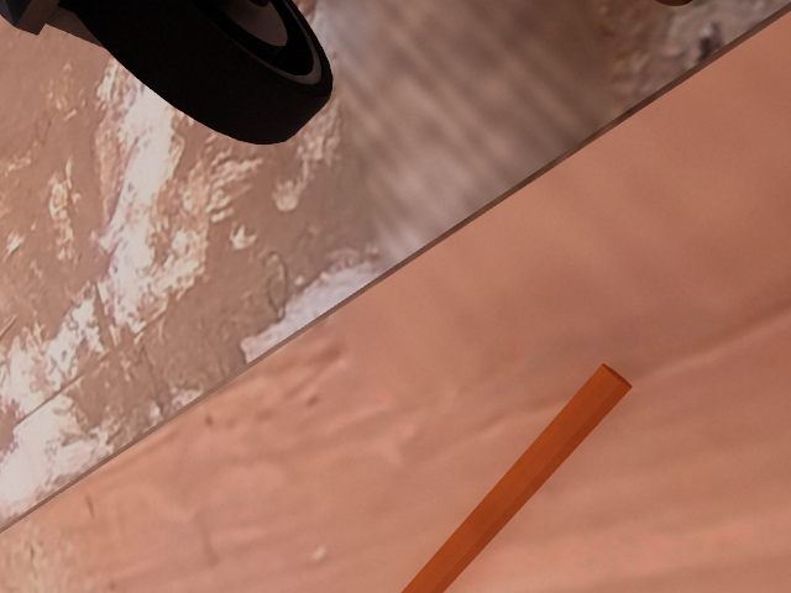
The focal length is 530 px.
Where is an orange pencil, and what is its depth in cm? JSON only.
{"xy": [538, 465], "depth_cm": 16.5}
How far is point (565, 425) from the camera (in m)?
0.161
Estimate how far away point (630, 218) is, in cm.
15.8
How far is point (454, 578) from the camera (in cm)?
18.1
